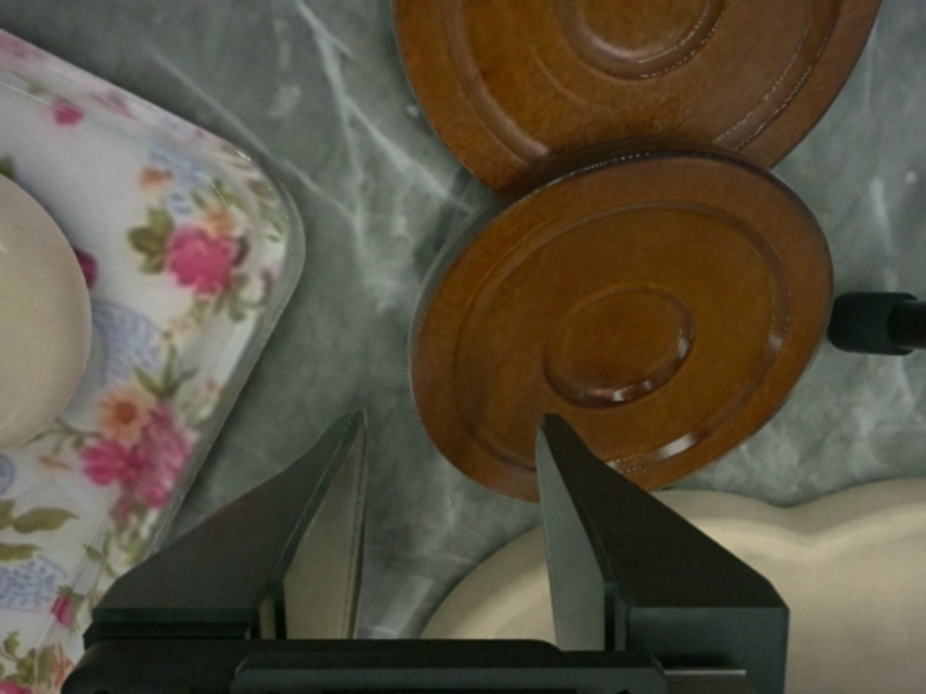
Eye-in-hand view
Up or down, in the image from the gripper's camera, to point the fingers at pixel (716,68)?
Answer: Up.
Aligning with pixel (133,328). Lateral correction? Vertical correction?
Answer: 7.9 centimeters left, 2.8 centimeters up.
What about pixel (321,391), within 10 centimeters of the jaw tips? Reply YES or NO.
Answer: YES.
